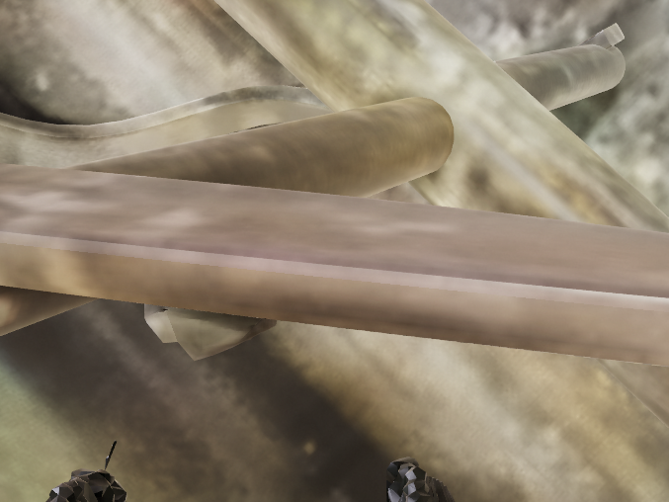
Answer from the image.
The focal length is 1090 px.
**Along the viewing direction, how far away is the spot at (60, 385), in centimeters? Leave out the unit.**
37.7

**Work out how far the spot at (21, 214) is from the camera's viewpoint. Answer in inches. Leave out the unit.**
4.2

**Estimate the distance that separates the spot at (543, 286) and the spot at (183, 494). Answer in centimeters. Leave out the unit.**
30.3

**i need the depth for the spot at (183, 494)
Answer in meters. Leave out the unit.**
0.371

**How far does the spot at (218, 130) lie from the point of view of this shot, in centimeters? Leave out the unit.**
42.2

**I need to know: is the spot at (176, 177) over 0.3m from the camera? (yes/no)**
No

